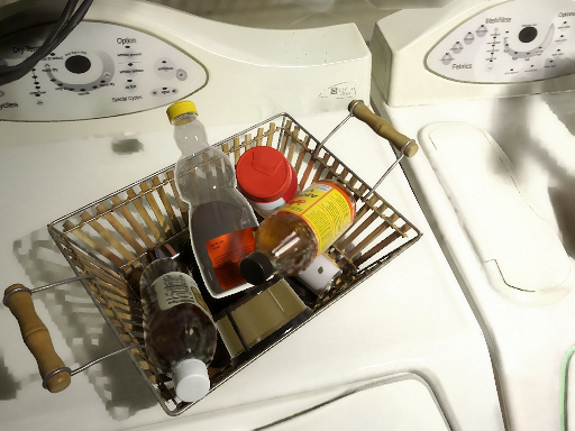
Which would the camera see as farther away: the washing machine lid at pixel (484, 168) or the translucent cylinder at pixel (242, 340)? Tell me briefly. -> Probably the washing machine lid.
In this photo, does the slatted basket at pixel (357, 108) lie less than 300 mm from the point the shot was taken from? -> No.
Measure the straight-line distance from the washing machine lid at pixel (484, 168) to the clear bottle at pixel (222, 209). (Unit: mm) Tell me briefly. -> Straight line: 421 mm.
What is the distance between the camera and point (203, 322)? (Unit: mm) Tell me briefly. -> The camera is 488 mm from point (203, 322).
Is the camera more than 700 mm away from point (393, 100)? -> Yes.
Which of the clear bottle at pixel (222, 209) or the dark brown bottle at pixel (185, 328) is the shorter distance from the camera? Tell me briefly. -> The dark brown bottle is closest.
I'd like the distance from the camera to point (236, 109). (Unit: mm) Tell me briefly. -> About 816 mm from the camera.
